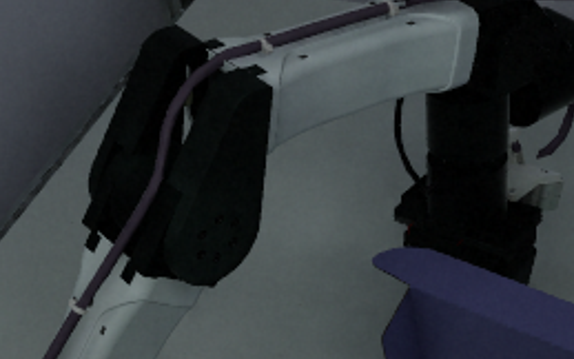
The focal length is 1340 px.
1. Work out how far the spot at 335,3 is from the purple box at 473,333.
590 mm.
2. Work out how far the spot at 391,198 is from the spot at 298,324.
162 mm.
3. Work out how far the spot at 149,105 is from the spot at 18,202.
606 mm.
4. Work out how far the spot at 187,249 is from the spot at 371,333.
374 mm.
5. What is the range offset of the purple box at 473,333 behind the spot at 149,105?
157 mm.
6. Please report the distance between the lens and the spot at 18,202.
1344 mm.
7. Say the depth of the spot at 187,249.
756 mm.
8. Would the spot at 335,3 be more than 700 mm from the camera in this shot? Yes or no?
Yes.
